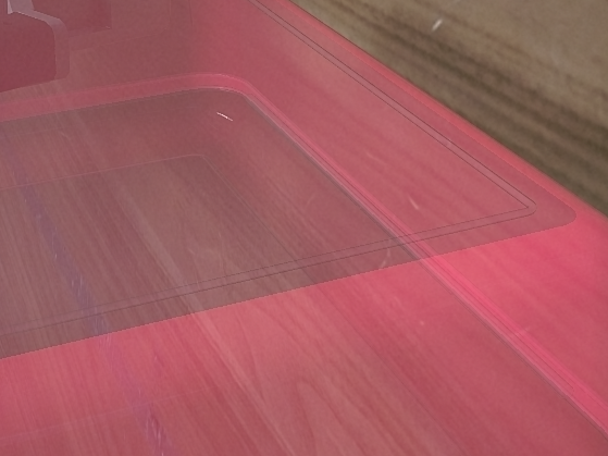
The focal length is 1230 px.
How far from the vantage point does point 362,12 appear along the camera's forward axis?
0.402 m

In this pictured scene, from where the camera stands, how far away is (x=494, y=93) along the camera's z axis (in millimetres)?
331

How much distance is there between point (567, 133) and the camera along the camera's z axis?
302 millimetres

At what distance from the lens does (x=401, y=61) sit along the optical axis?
37.8cm

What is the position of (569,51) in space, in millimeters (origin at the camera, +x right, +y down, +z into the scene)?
(65, -43, 302)

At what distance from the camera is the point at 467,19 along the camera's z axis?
345 mm

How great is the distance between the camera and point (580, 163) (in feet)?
0.975

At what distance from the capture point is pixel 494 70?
13.06 inches

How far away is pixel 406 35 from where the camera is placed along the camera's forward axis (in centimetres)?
37.6

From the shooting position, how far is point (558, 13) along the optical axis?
0.307m
